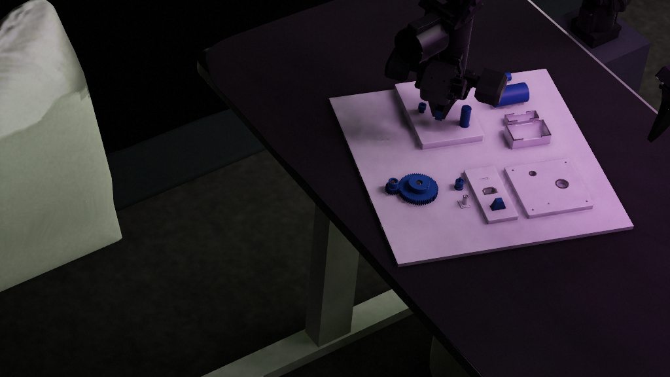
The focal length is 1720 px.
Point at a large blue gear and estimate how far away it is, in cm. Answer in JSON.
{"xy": [407, 194], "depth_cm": 266.4}
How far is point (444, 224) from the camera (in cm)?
263.6
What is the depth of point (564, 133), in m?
2.807
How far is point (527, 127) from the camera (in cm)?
279.5
